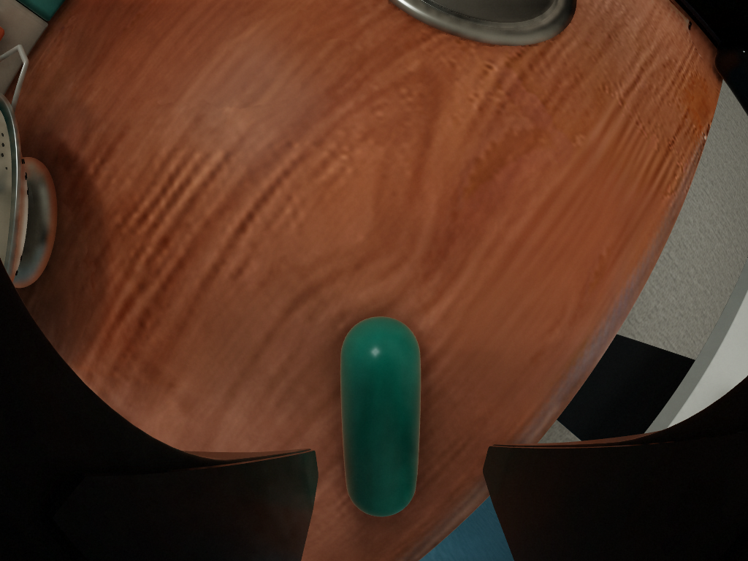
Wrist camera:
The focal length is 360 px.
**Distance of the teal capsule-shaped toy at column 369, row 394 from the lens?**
10.0 centimeters

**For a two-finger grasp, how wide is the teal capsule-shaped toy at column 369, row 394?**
2.4 centimeters

